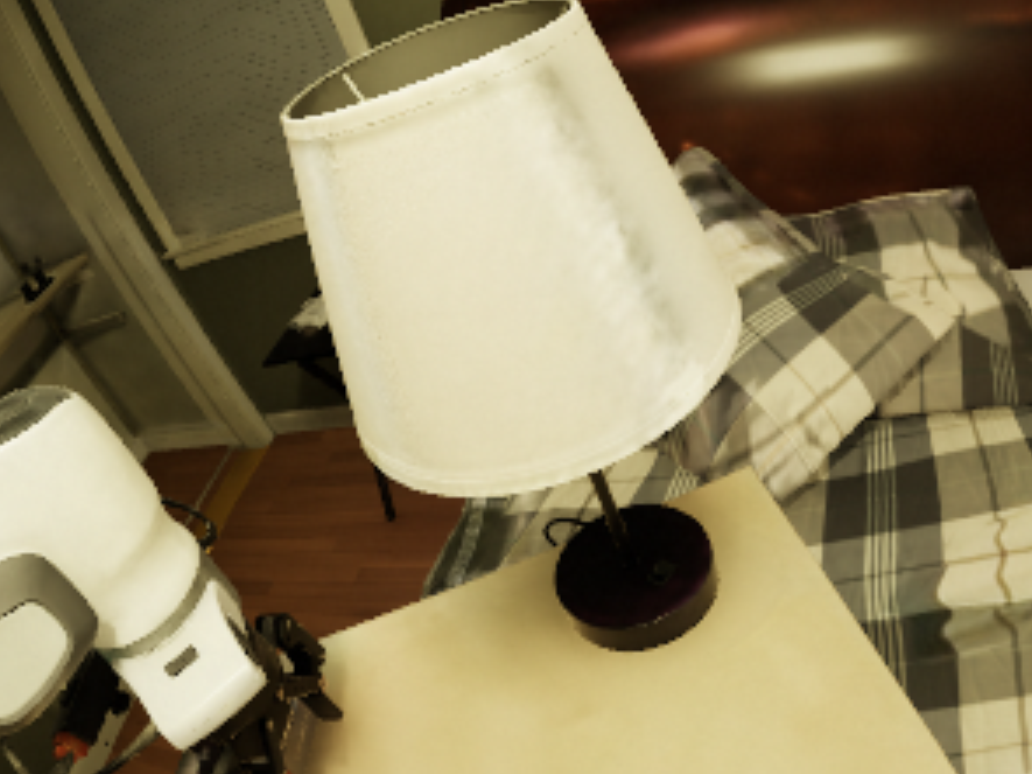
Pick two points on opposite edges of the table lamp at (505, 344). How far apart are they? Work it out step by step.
True size: about 19.6 cm
Edges: (346, 387), (734, 283)
Apparent size = sqrt((734 - 346)^2 + (387 - 283)^2) = 402 px
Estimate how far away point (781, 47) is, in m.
1.331
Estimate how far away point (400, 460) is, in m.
0.362
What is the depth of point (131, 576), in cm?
33.2
